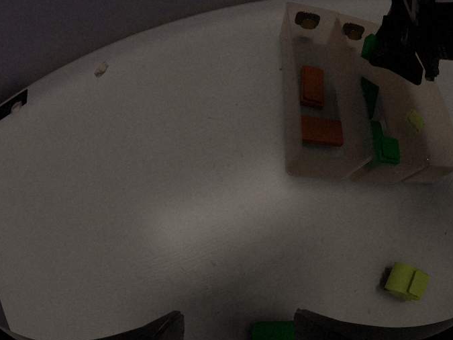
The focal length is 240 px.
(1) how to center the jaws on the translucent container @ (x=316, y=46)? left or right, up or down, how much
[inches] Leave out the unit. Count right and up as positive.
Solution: (5.7, 6.7)
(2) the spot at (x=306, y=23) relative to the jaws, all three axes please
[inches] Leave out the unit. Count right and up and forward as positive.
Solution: (4.7, 7.9, 11.1)
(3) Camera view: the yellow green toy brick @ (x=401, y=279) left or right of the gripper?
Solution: right
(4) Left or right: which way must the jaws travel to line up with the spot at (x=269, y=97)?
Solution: right
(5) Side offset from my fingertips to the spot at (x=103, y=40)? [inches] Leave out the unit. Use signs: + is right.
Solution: -8.3
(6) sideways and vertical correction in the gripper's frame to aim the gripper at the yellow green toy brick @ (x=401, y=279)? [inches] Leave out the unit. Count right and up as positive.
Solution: (7.2, -3.2)
